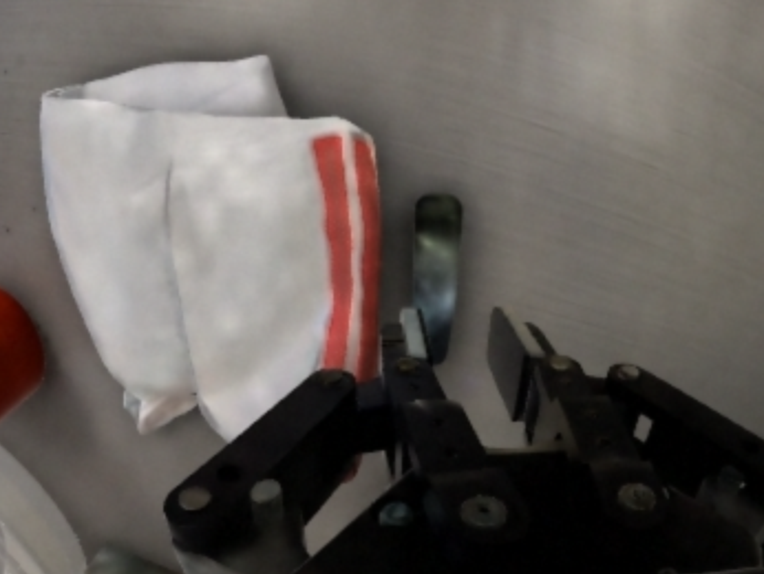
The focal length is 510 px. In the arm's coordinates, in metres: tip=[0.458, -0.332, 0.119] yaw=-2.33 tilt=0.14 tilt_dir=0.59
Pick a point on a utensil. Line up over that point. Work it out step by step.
Utensil: at (427, 246)
Spot straight below the gripper: (453, 289)
Gap right in the image: about -0.012 m
Gap up in the image: about 0.018 m
Image right, in the arm's axes = (cos(yaw), sin(yaw)) = (cos(-2.33), sin(-2.33)) = (-0.688, -0.725)
Image up, in the arm's axes = (-sin(yaw), cos(yaw)) = (0.725, -0.688)
Move = gap right * image right + gap up * image up = -0.012 * (-0.688, -0.725) + 0.018 * (0.725, -0.688) = (0.021, -0.004) m
New position = tip + move = (0.458, -0.332) + (0.021, -0.004) = (0.479, -0.336) m
Distance to move = sqrt(0.021^2 + (-0.004)^2) = 0.021 m
Lined up before moving (within 0.02 m)? 0.021 >= 0.02, so no
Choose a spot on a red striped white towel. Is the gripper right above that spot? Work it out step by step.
Red striped white towel: at (173, 301)
Spot straight below the gripper: (453, 289)
Gap right in the image: about -0.125 m
Gap up in the image: about -0.009 m
Image right, in the arm's axes = (cos(yaw), sin(yaw)) = (cos(-2.33), sin(-2.33)) = (-0.688, -0.725)
Image up, in the arm's axes = (-sin(yaw), cos(yaw)) = (0.725, -0.688)
Move = gap right * image right + gap up * image up = -0.125 * (-0.688, -0.725) + (-0.009) * (0.725, -0.688) = (0.079, 0.097) m
New position = tip + move = (0.458, -0.332) + (0.079, 0.097) = (0.537, -0.235) m
Distance to move = sqrt(0.079^2 + 0.097^2) = 0.125 m
Lined up (within 0.02 m)? 0.125 >= 0.02, so no
